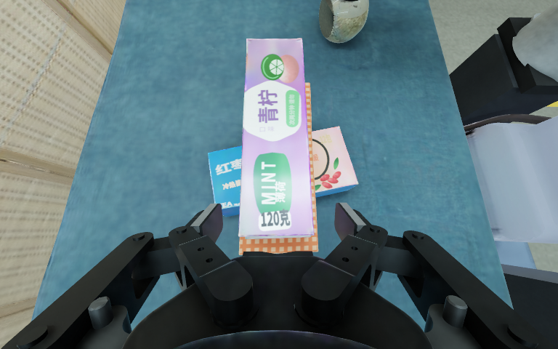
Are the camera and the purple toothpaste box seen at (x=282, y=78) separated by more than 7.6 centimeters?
yes
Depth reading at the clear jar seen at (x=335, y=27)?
37.4 centimeters
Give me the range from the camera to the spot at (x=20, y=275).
67.6 centimeters
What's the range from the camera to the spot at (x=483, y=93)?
45.0 centimeters
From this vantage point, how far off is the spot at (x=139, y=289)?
9.0 centimeters
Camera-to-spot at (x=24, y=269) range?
68.2 centimeters
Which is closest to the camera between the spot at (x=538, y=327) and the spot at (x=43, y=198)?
the spot at (x=538, y=327)
